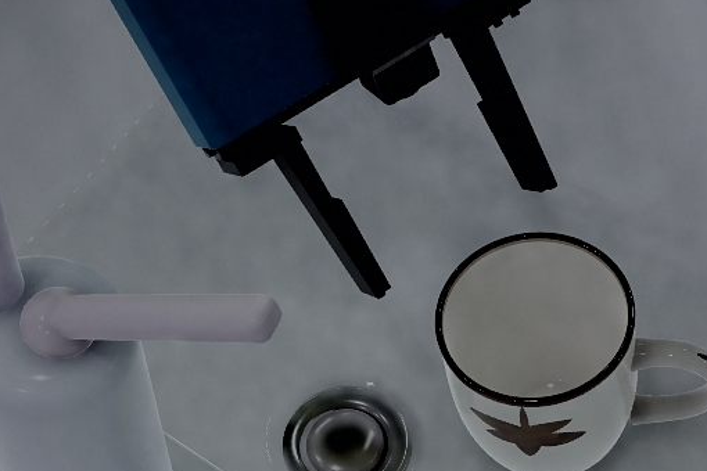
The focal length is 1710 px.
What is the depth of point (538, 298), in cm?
71.7
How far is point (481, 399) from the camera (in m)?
0.655
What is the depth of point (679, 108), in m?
0.746
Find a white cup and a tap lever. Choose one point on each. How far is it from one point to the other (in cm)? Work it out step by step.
White cup: pixel (566, 374), depth ≈ 74.4 cm
Tap lever: pixel (252, 317), depth ≈ 39.4 cm
Gap across the image ≈ 11.4 cm
Depth gap = 74.4 - 39.4 = 35.0 cm
Total distance = √(gap across the image² + depth gap²) = √(11.4² + 35.0²) = 36.8 cm
